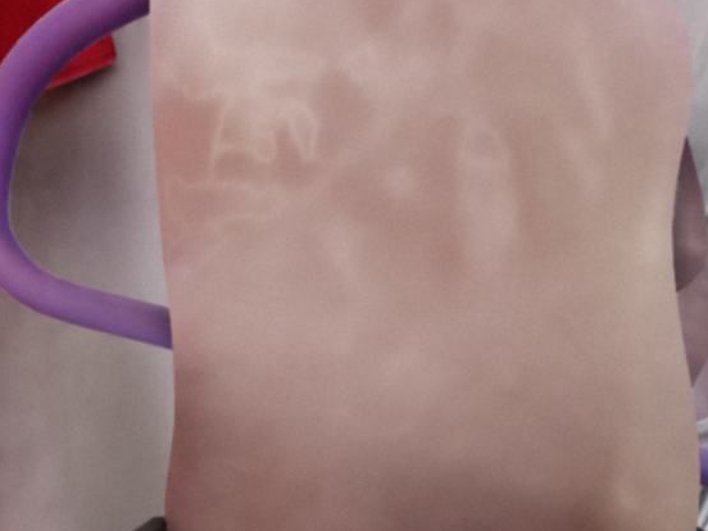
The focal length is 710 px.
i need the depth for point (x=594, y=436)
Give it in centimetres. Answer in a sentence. Point (x=594, y=436) has a depth from the camera of 7.1 cm.
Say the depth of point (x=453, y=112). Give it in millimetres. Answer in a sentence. The camera sees point (x=453, y=112) at a depth of 70 mm.
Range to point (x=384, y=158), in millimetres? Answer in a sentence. From the lens, point (x=384, y=158) is about 72 mm away.
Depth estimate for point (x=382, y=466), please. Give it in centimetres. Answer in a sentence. Point (x=382, y=466) has a depth from the camera of 8.2 cm.
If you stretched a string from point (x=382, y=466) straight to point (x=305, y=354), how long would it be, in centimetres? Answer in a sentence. The distance from point (x=382, y=466) to point (x=305, y=354) is 1.6 cm.
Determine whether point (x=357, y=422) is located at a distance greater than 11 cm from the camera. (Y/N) N
